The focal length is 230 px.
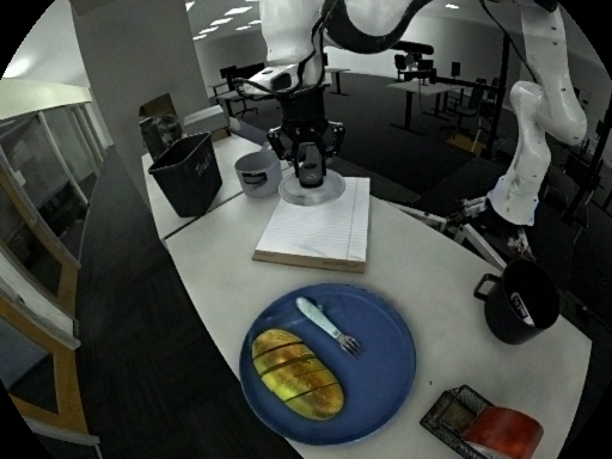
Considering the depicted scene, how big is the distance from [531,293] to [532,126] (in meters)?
0.425

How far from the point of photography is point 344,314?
344 millimetres

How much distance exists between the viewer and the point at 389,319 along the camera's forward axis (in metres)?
0.326

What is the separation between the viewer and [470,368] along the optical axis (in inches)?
9.61

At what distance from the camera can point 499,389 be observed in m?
0.205

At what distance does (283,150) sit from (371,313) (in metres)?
0.328

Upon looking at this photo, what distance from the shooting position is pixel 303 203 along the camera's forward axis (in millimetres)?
405

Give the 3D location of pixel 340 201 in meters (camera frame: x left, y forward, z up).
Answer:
(-0.079, 0.539, 0.065)

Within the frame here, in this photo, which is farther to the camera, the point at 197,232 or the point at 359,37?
the point at 197,232

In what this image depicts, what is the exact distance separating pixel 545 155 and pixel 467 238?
0.323 meters

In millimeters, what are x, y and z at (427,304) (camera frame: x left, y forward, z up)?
(-199, 337, -123)

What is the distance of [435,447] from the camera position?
0.579 feet

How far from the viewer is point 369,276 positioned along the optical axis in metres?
0.393

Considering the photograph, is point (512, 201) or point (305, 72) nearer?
point (305, 72)

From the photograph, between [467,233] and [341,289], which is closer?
[341,289]

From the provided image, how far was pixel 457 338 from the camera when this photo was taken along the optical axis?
28.3 cm

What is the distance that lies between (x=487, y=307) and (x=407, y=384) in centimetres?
17.4
